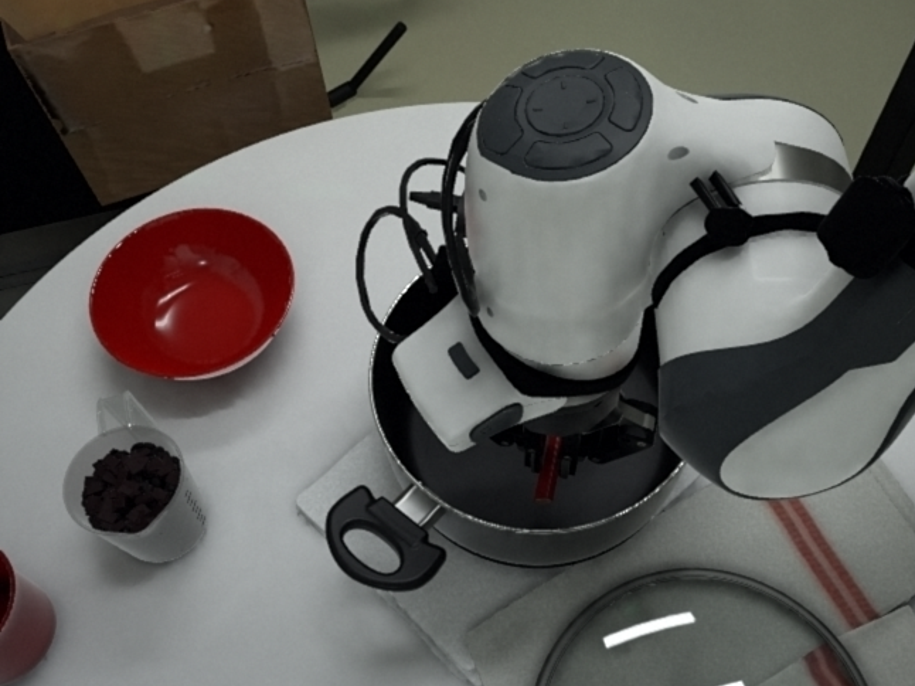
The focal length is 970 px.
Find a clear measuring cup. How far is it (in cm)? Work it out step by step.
Location: (112, 415)
Endpoints: (89, 442), (187, 551)
Apparent span = sqrt((187 - 89)**2 + (551 - 442)**2) = 147 px
Actual span ~ 10.8 cm
Depth = focal length * actual span / apparent span = 970 * 10.8 / 147 = 71.3 cm
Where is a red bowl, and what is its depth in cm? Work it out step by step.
Location: (207, 318)
Endpoints: (89, 294), (293, 294)
Apparent span = 293 - 89 = 204 px
Actual span ~ 15.8 cm
Depth = focal length * actual span / apparent span = 970 * 15.8 / 204 = 75.1 cm
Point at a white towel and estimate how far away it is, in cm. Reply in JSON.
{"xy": [445, 620], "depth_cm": 70.3}
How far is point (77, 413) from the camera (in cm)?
78.1
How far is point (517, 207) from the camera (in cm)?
38.2
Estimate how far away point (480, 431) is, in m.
0.491
